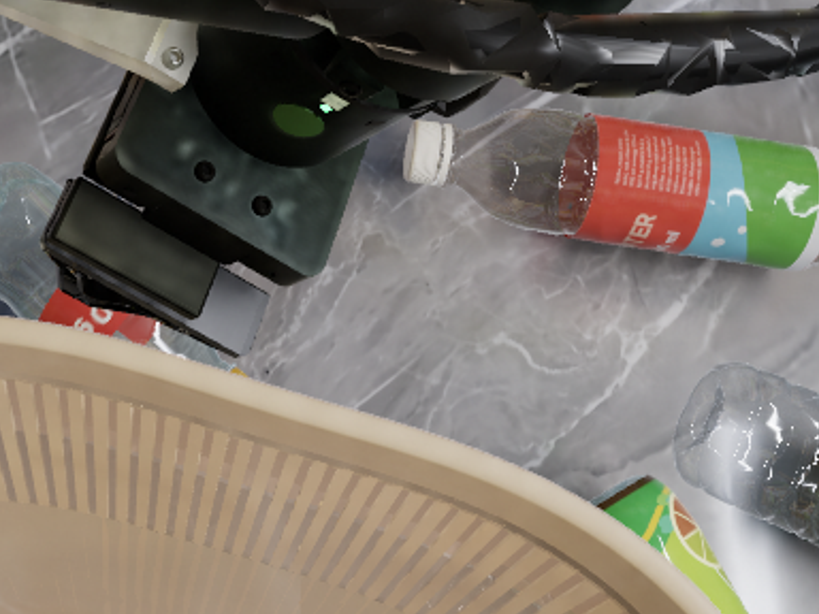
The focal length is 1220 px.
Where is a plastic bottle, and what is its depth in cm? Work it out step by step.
Pixel: (672, 169)
Edge pixels: (638, 249), (657, 123)
Size in the image = sqrt((657 - 638)^2 + (249 - 123)^2) = 127 px
Real size: about 6.0 cm
Distance from the camera = focal length * real size / size in the image = 1220 * 6.0 / 127 = 57.6 cm
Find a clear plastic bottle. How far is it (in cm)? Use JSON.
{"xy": [730, 431], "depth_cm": 50.9}
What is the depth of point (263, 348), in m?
0.564
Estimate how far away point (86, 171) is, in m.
0.315
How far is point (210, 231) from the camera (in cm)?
31.4
